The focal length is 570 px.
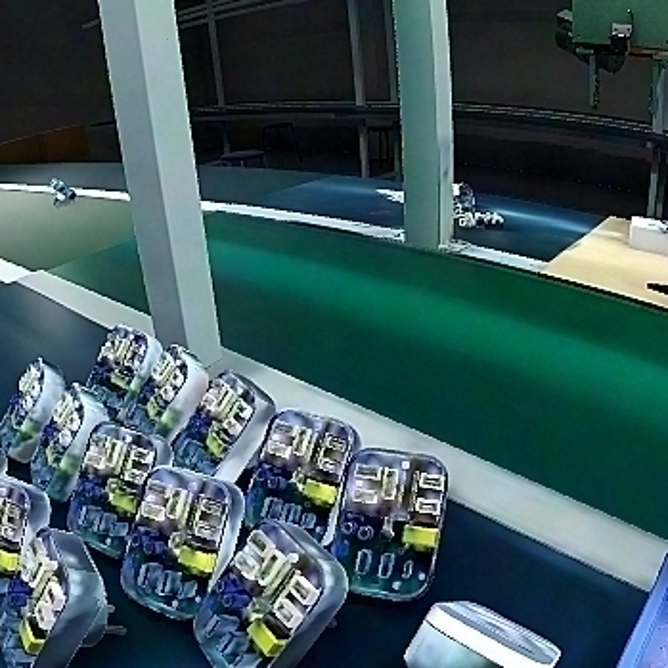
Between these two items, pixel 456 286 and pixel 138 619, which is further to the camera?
pixel 456 286

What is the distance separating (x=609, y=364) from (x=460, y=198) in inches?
21.45

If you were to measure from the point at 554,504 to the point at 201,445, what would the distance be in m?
0.253

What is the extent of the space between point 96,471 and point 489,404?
0.325m

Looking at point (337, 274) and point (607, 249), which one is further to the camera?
point (607, 249)

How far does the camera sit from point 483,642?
0.194m

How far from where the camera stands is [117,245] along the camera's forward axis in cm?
98.0

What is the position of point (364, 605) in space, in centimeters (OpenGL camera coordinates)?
(2.1, -15.2, -29.6)

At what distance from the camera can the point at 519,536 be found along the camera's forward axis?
339 millimetres

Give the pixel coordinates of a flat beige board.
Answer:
(598,253)

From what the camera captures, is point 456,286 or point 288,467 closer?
point 288,467

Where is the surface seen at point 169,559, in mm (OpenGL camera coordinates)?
(-90, -128, -292)

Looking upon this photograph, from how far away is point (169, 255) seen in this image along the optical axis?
0.480 metres

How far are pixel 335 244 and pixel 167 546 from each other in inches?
26.40

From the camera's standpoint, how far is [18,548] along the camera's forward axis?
270mm

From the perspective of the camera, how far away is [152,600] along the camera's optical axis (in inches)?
11.36

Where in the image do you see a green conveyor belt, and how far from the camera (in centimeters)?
[425, 326], 62.4 centimeters

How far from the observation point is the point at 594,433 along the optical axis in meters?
0.439

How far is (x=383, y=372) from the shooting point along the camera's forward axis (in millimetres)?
538
